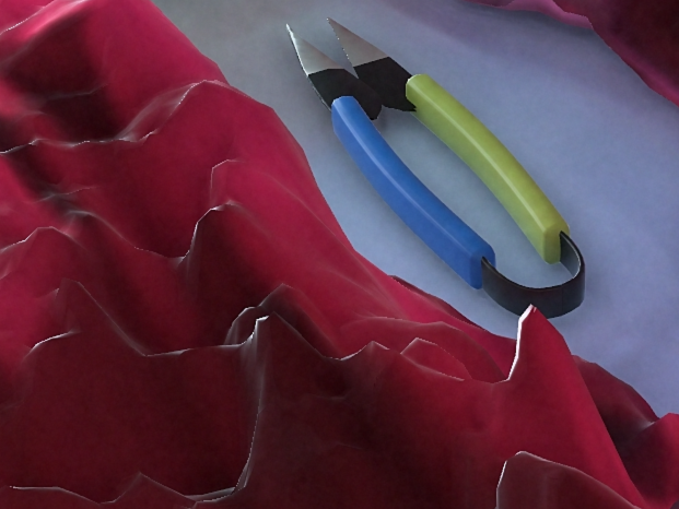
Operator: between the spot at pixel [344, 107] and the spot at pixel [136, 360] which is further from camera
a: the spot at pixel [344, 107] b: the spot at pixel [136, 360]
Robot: a
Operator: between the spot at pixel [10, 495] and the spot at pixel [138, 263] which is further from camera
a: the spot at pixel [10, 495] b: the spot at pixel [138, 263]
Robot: b
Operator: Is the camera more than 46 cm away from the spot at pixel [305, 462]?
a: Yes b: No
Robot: b
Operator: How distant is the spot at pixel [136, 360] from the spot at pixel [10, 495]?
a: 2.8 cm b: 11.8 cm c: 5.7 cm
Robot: a
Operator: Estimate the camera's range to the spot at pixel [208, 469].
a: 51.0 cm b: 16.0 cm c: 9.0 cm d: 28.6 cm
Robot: d
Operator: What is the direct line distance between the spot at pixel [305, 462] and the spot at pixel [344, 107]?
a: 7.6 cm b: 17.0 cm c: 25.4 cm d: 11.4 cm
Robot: b
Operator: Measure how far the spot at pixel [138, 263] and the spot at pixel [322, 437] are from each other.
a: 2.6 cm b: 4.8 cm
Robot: b
